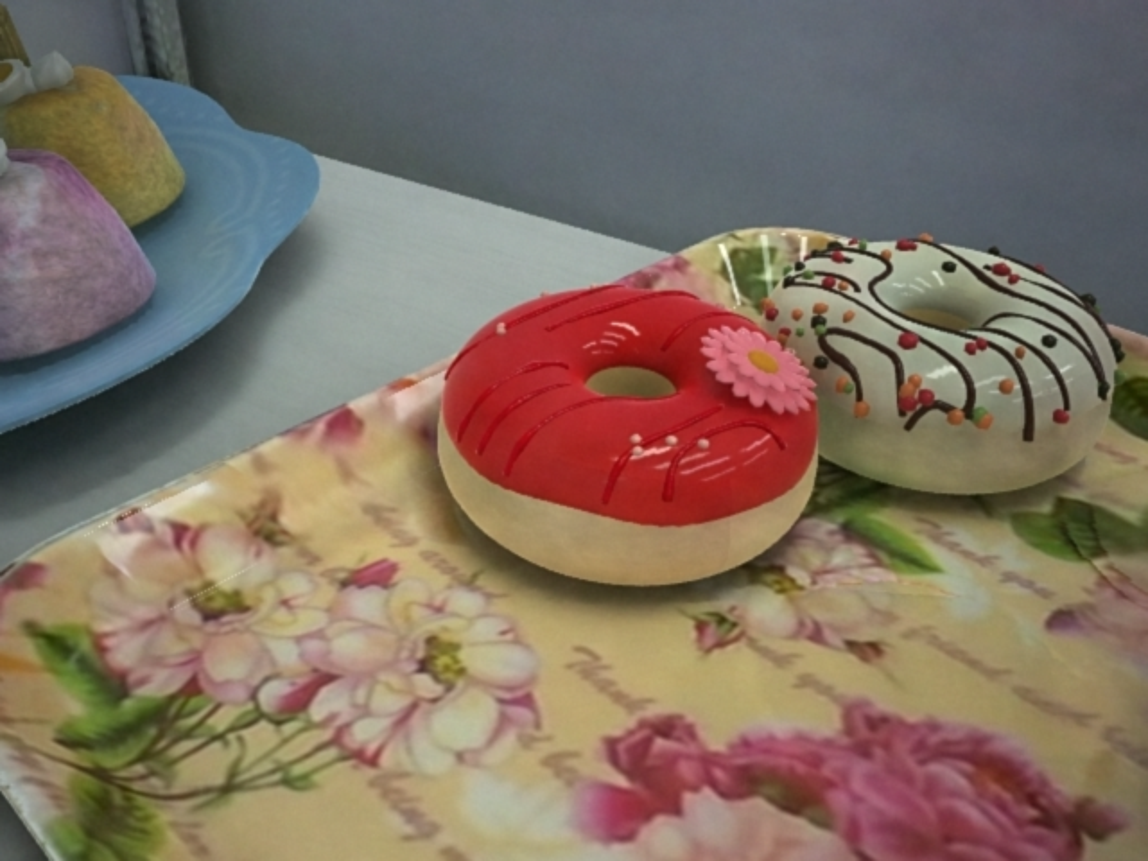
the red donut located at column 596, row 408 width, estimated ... 62 millimetres
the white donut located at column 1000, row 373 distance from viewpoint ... 177 millimetres
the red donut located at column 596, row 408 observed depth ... 161 millimetres
